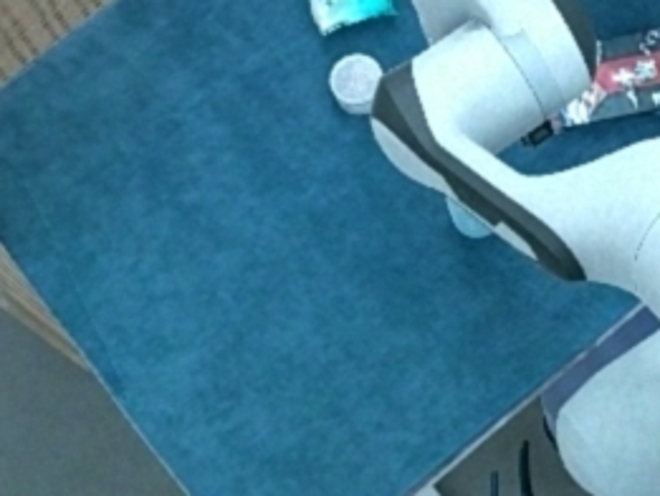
[INFO] greater camera distance (the point at (562, 183), the point at (658, 489)): The point at (658, 489).
[INFO] the point at (499, 39) distance from lens: 46 inches.
[INFO] the point at (598, 188) distance to camera: 40 inches.
[INFO] relative depth the point at (658, 84) wrt the point at (592, 241): 28 inches.
